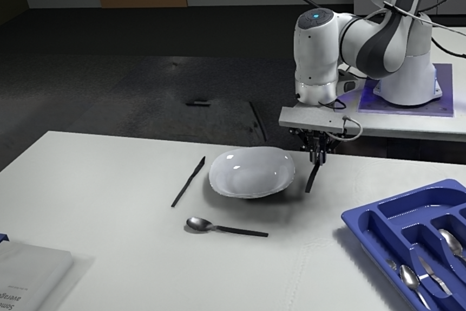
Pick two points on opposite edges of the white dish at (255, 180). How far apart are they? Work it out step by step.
Physical size ≈ 21.1 cm
Edges: (209, 172), (294, 172)
Size in the image = 294 - 209 = 85 px
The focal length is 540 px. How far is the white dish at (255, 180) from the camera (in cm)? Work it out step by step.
Depth = focal length × physical size / size in the image = 540 × 21.1 / 85 = 134.0 cm
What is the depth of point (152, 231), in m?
1.23
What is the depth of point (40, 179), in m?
1.48
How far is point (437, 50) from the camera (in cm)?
184.5
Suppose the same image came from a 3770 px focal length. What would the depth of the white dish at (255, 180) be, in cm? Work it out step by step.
Depth = focal length × physical size / size in the image = 3770 × 21.1 / 85 = 935.8 cm
